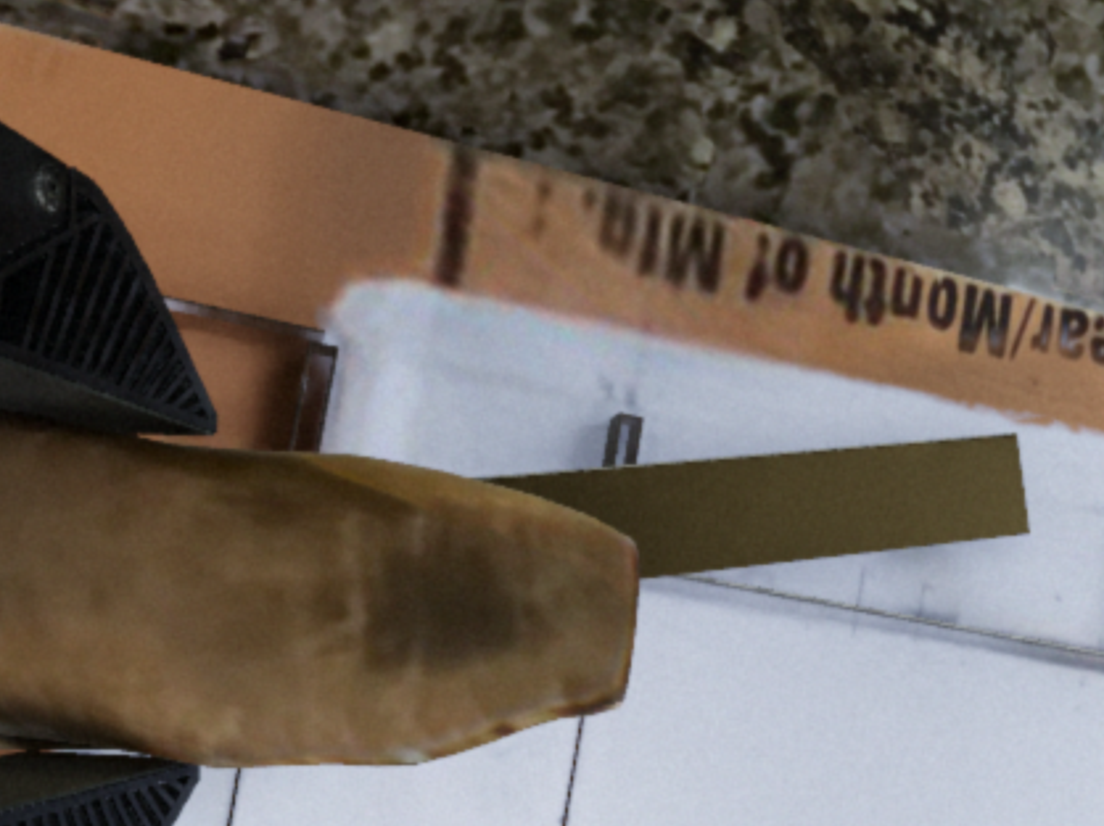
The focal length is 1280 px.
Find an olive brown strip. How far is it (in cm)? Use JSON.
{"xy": [717, 494], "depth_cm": 27.1}
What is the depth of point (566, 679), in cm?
19.0
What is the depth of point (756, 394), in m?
0.282
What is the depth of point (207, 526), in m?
0.173
